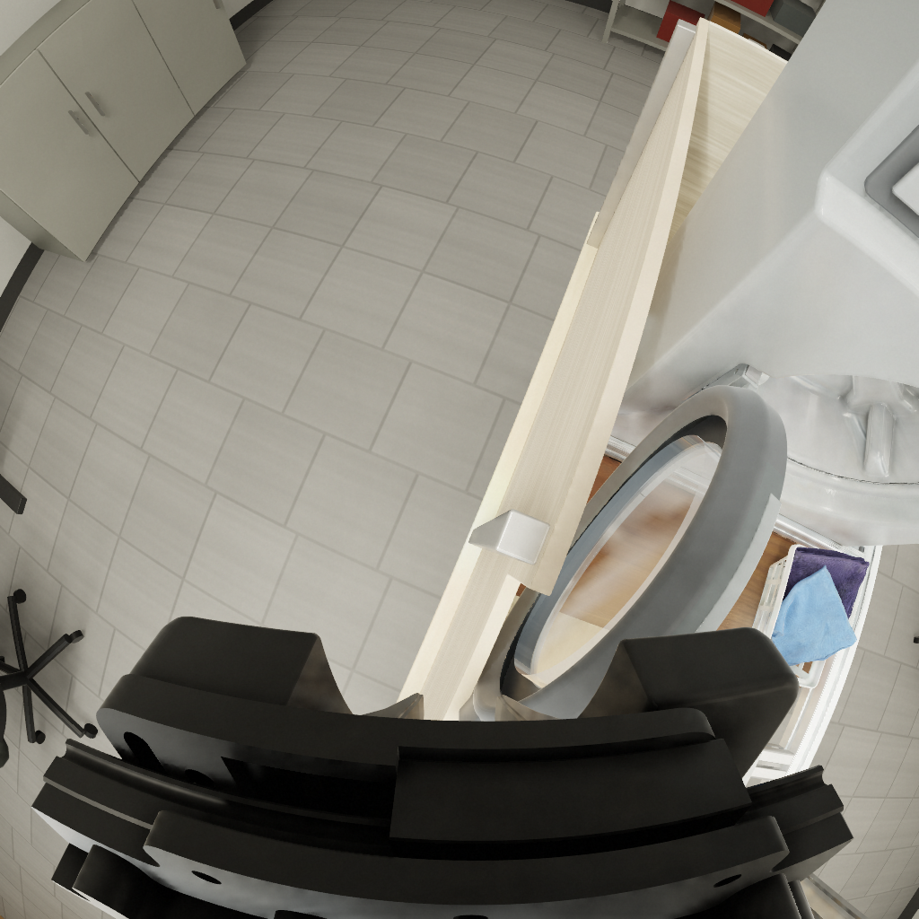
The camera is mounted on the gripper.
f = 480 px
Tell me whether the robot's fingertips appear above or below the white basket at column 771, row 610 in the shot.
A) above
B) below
B) below
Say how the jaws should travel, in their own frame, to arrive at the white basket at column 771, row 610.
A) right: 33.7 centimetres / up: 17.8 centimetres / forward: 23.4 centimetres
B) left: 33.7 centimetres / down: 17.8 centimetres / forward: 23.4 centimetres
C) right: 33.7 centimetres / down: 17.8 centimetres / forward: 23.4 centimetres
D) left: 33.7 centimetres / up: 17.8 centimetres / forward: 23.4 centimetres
C) right: 33.7 centimetres / down: 17.8 centimetres / forward: 23.4 centimetres
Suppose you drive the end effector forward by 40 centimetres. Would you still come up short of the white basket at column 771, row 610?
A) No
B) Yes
A) No
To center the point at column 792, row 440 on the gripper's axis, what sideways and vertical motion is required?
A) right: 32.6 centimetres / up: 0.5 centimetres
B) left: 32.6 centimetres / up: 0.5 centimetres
A) right: 32.6 centimetres / up: 0.5 centimetres
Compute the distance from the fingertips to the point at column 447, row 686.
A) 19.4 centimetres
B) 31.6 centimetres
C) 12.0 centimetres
A) 19.4 centimetres
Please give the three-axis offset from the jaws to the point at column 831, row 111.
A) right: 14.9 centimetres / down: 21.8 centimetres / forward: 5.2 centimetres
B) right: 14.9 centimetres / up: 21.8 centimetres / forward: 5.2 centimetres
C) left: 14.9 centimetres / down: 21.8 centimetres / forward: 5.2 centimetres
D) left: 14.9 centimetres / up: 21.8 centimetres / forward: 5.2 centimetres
B) right: 14.9 centimetres / up: 21.8 centimetres / forward: 5.2 centimetres
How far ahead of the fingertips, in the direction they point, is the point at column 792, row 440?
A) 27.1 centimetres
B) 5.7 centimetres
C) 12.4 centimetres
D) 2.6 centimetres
A) 27.1 centimetres
